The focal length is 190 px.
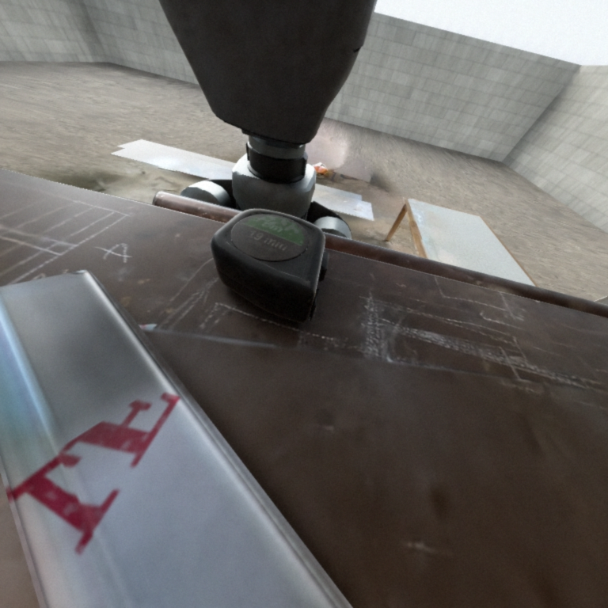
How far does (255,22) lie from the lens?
0.487ft

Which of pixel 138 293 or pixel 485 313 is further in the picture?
pixel 485 313

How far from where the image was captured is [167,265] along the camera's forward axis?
147 mm

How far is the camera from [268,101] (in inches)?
7.65

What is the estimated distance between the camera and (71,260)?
0.448ft

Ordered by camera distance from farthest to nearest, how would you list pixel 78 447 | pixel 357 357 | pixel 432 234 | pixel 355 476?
pixel 432 234, pixel 357 357, pixel 355 476, pixel 78 447

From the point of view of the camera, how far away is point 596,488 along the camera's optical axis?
10.0 centimetres

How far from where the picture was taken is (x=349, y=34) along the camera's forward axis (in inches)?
6.00

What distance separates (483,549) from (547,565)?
0.094ft

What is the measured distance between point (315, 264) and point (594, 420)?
21.2cm

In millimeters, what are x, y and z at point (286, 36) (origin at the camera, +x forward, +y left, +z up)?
(152, 14, 219)

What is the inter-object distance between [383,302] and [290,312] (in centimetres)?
8.6

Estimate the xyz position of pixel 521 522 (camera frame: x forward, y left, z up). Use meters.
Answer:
(0.088, -0.102, -0.103)

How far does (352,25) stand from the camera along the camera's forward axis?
14.8 cm

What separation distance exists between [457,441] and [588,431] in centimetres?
9.6

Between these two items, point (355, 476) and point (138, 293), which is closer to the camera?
point (355, 476)

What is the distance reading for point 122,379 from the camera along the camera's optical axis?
0.198ft

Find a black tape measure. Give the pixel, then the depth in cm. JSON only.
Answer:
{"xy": [278, 257], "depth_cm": 11.3}
